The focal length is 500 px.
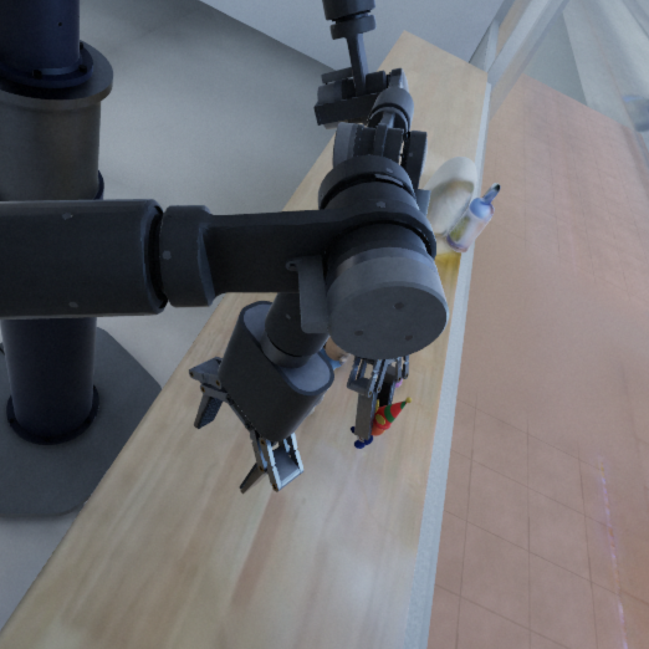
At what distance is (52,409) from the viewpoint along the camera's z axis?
116.7 cm

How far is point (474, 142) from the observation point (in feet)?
5.09

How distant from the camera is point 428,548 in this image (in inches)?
28.84

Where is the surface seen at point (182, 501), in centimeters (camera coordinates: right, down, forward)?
(-16.9, 20.9, 61.1)

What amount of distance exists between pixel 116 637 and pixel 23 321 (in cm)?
61.5

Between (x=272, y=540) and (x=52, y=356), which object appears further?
(x=52, y=356)

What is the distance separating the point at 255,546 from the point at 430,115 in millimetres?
1400

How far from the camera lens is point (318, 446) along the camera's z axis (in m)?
0.72

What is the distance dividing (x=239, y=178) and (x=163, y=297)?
212.4cm

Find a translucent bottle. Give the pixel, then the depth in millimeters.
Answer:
(460, 240), 1116 millimeters

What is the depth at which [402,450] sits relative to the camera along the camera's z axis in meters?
0.77

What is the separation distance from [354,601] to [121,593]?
0.26m

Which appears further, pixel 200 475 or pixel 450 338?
pixel 450 338

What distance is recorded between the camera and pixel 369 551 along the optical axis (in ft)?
2.15

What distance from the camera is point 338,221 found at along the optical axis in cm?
23.9

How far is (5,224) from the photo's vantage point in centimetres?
22.8

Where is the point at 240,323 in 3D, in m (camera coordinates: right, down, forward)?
(-0.064, -0.002, 0.385)

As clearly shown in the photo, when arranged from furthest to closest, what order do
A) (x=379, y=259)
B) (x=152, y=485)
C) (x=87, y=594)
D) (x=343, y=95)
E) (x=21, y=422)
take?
(x=21, y=422), (x=343, y=95), (x=152, y=485), (x=87, y=594), (x=379, y=259)
